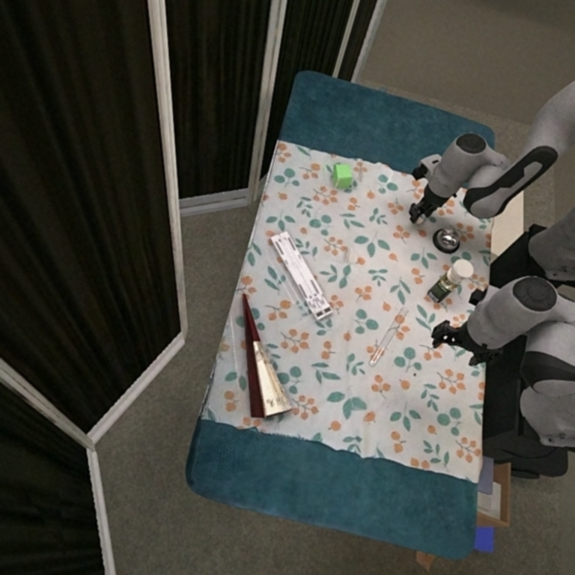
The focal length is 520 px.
From the lens, the green cube located at [344, 178] is about 5 ft away.
The camera sees the long white bar located at [290, 259] at a depth of 5 ft.
The distance between the lens and the meat can located at [445, 290] is 5 ft.
